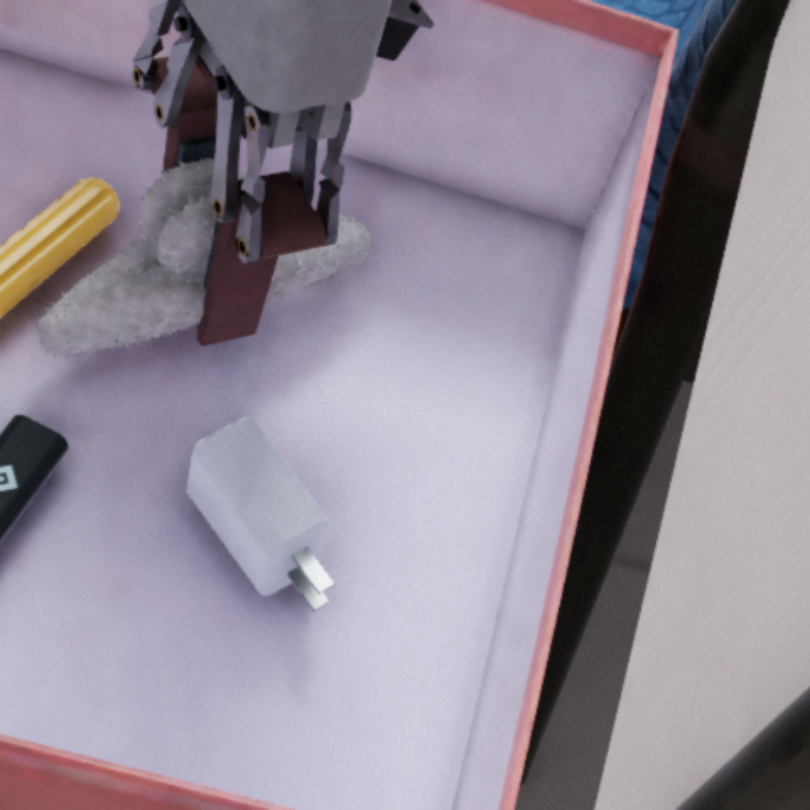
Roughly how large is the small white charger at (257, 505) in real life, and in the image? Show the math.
Actual size ~ 6.7 cm
Endpoints: (207, 436), (328, 603)
Size in pixels = sqrt((328 - 207)**2 + (603 - 436)**2) = 206 px
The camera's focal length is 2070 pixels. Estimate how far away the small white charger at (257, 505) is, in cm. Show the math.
Distance = focal length * actual size / size in pixels = 2070 * 6.7 / 206 = 67.3 cm
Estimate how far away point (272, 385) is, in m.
0.73
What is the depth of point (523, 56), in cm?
72.6
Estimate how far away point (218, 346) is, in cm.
73.2
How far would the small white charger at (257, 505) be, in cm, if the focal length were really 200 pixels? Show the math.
Distance = focal length * actual size / size in pixels = 200 * 6.7 / 206 = 6.5 cm
